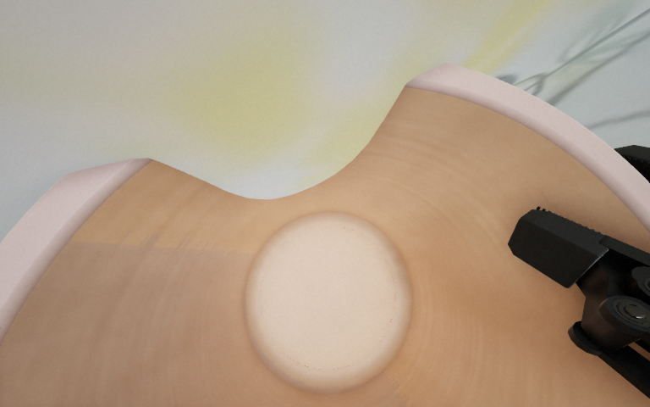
Q1. distance camera the point at (x=363, y=250)
In cm, please.
A1. 20.6 centimetres.

Q2. Taking 22 centimetres as the threshold, is the point at (x=474, y=387) beyond it from the camera? (yes/no)
A2. No.

Q3. In this picture, how far from the camera is the point at (x=164, y=282), in cm?
A3. 8.4 centimetres.

Q4. Measured from the camera, is the point at (x=636, y=219) farther than the point at (x=423, y=323)? (yes/no)
A4. No.

Q5. Estimate the camera's range to the point at (x=645, y=300). In cm, please.
A5. 4.7 centimetres.

